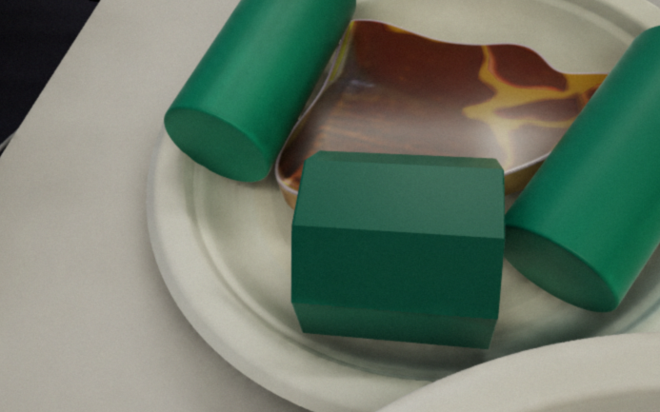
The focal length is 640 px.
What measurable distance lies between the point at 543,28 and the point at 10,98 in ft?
4.607

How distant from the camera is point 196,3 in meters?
0.233

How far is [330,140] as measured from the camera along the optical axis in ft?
0.551

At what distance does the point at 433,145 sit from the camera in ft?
0.532

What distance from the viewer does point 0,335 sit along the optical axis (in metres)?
0.165

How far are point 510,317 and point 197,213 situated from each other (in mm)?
80

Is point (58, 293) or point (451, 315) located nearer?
point (451, 315)

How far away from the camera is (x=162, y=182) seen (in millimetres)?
164

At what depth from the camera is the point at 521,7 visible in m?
0.193

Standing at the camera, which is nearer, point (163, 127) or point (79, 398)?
point (79, 398)

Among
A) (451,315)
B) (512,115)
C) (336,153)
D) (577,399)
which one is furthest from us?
(512,115)

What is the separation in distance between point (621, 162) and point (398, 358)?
0.061 meters

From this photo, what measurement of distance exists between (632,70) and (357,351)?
0.086 meters

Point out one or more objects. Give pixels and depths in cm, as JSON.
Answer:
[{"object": "green cylinder", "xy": [593, 216], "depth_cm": 12.3}, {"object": "green eight sided block", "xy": [382, 248], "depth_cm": 11.9}]

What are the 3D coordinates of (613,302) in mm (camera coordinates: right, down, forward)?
(57, 19, 126)

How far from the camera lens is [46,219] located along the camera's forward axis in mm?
185

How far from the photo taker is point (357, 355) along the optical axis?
13.6 cm

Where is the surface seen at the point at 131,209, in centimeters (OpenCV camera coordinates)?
(-5.7, 0.1, 18.2)
